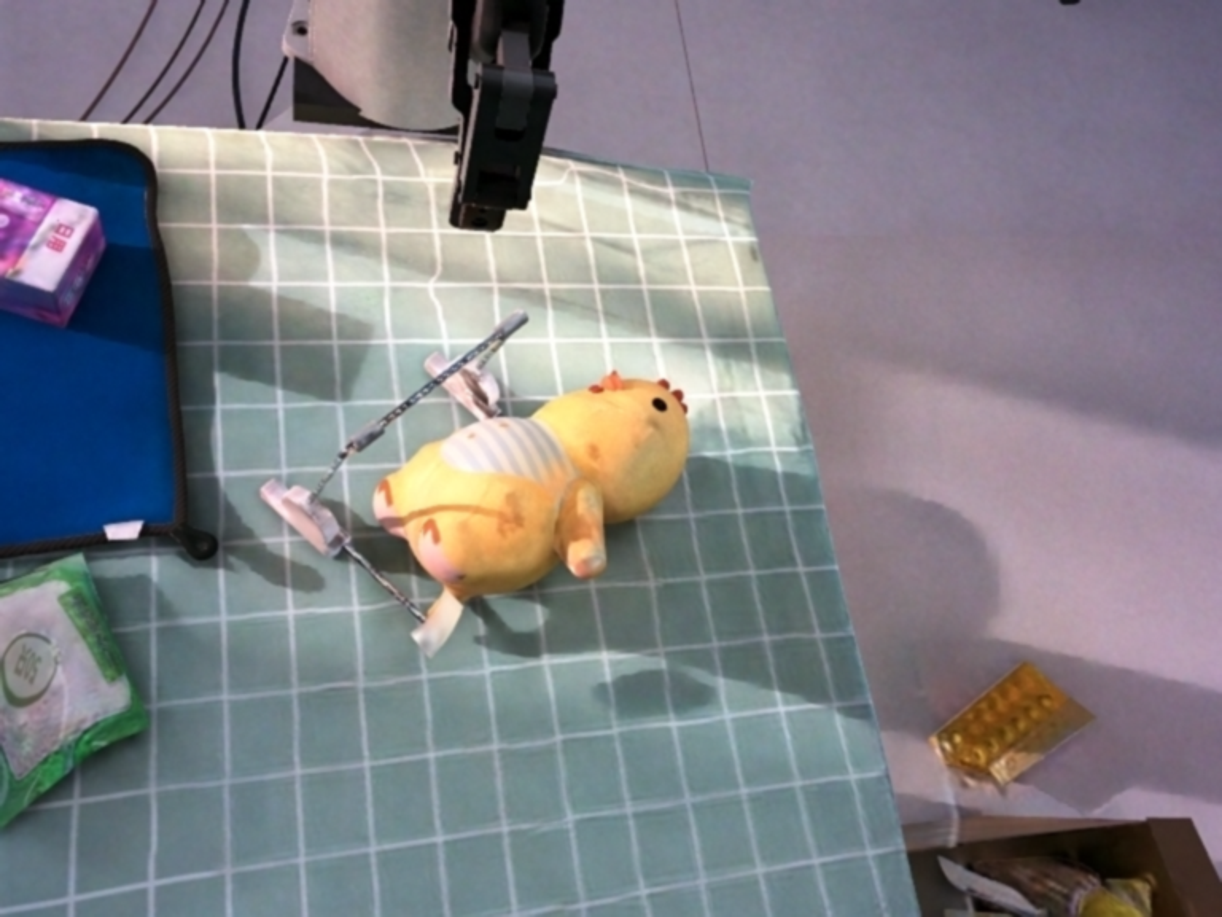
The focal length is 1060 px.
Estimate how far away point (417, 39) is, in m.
0.750
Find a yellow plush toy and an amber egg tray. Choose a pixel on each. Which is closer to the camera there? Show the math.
Yellow plush toy: pixel (595, 448), depth ≈ 64.4 cm
Amber egg tray: pixel (1011, 737), depth ≈ 152.6 cm
Comparison: 64.4 < 152.6
Answer: yellow plush toy
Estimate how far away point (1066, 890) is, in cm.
129.3
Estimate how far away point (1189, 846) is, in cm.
131.6
